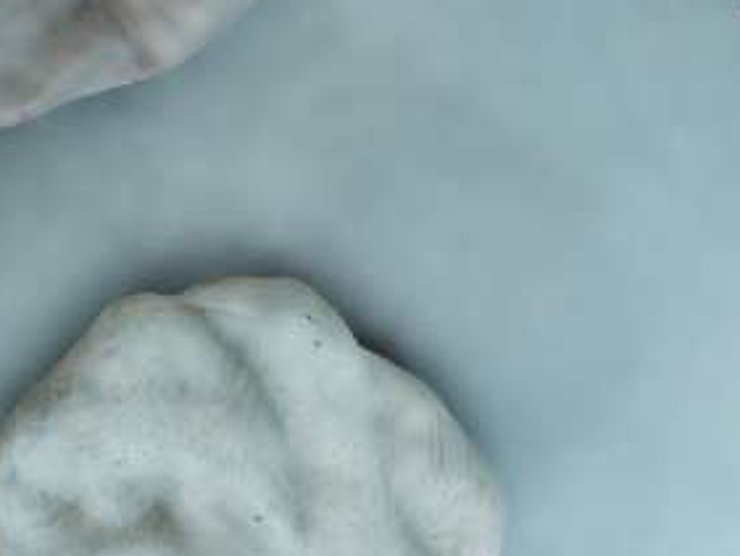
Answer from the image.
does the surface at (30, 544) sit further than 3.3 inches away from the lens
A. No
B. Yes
B

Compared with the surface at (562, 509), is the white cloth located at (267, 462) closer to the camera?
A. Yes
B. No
A

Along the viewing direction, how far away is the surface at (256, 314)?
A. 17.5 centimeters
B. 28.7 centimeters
A

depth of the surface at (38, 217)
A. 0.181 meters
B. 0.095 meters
A

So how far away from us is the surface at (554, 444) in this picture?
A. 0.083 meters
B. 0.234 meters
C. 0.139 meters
B

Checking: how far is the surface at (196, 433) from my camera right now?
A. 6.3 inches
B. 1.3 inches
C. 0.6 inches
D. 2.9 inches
A

